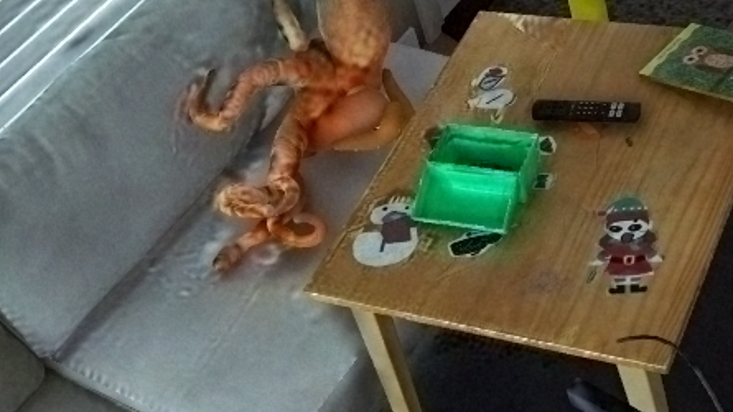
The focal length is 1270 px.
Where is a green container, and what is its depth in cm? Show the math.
Pixel: (457, 203)
Edges: (425, 169), (533, 185)
Size in the image = √((533 − 425)² + (185 − 169)²) = 109 px
Physical size ≈ 14.9 cm
Depth = focal length × physical size ÷ size in the image = 1270 × 14.9 ÷ 109 = 173.6 cm
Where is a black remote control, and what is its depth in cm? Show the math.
Pixel: (559, 111)
Edges: (532, 110), (640, 112)
Size in the image = √((640 − 532)² + (112 − 110)²) = 108 px
Physical size ≈ 15.4 cm
Depth = focal length × physical size ÷ size in the image = 1270 × 15.4 ÷ 108 = 181.1 cm
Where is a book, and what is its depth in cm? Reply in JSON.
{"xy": [687, 68], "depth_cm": 180.3}
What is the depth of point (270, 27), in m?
2.768
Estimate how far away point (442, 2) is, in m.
3.637
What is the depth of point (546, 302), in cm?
157.4
